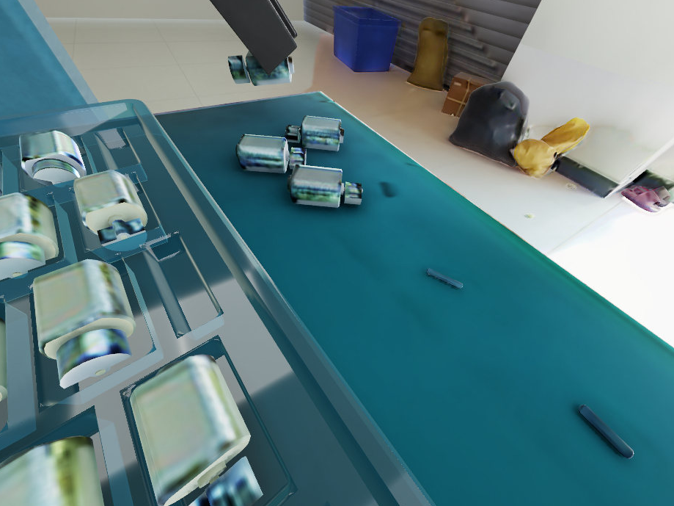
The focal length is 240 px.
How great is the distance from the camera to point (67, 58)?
13.98 inches

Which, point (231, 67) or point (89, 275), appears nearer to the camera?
point (89, 275)

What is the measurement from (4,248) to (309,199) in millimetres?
107

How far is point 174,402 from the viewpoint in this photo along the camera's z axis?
2.22 inches

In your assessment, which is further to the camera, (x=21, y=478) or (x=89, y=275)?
(x=89, y=275)

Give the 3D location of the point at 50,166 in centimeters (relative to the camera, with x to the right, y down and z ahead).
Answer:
(-12.6, -3.8, 10.9)

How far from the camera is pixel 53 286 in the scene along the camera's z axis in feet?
0.239

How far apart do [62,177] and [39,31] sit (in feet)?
1.146

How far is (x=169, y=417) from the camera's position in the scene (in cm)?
5.4

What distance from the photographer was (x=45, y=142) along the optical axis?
0.389ft

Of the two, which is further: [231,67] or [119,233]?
[231,67]

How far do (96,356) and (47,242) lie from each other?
0.062m

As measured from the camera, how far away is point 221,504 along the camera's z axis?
50 millimetres

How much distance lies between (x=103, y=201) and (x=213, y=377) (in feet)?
0.283

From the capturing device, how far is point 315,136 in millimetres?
160

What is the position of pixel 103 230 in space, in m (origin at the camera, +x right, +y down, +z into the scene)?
(-0.093, -0.008, 0.097)

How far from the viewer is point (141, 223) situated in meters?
0.101
